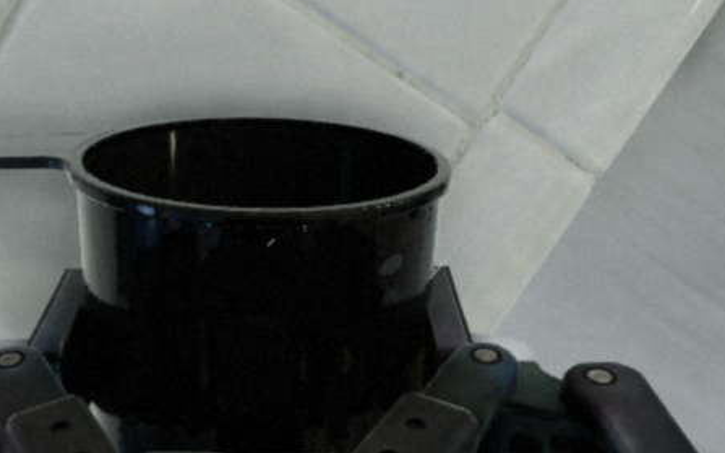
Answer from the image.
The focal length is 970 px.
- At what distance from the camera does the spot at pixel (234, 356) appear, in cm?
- 17.0 cm.
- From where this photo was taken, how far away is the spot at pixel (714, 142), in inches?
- 51.8 in.
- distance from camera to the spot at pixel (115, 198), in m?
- 0.166 m.
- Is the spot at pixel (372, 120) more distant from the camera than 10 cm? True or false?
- True.
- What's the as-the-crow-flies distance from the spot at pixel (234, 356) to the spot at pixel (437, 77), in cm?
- 10.5 cm.
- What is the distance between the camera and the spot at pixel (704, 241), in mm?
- 1354 mm.
